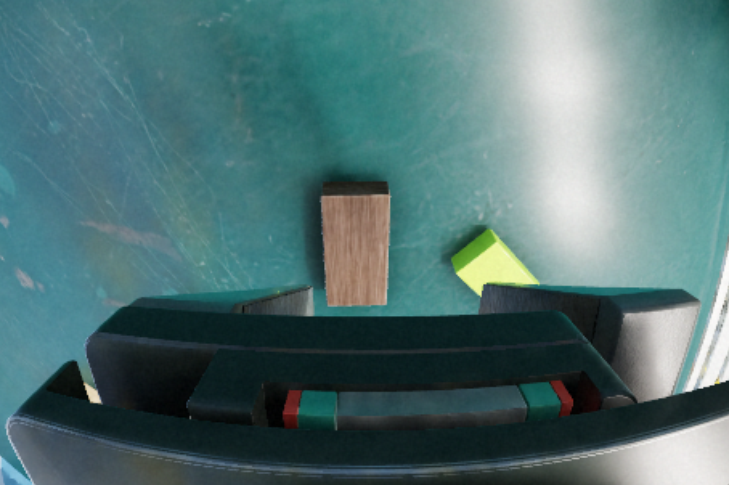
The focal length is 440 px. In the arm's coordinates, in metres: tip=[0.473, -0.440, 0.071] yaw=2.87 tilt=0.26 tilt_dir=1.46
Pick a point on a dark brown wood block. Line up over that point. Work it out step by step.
Dark brown wood block: at (349, 264)
Where the gripper would land: (387, 220)
Gap right in the image ~ -0.016 m
Gap up in the image ~ -0.022 m
Image right, in the arm's axes = (cos(yaw), sin(yaw)) = (cos(2.87), sin(2.87)) = (-0.963, 0.268)
Image up, in the arm's axes = (-sin(yaw), cos(yaw)) = (-0.268, -0.963)
Move = gap right * image right + gap up * image up = -0.016 * (-0.963, 0.268) + (-0.022) * (-0.268, -0.963) = (0.021, 0.017) m
New position = tip + move = (0.473, -0.440) + (0.021, 0.017) = (0.494, -0.423) m
Distance to move = sqrt(0.021**2 + 0.017**2) = 0.027 m
Lined up before the move (within 0.02 m)? 0.027 >= 0.02, so no
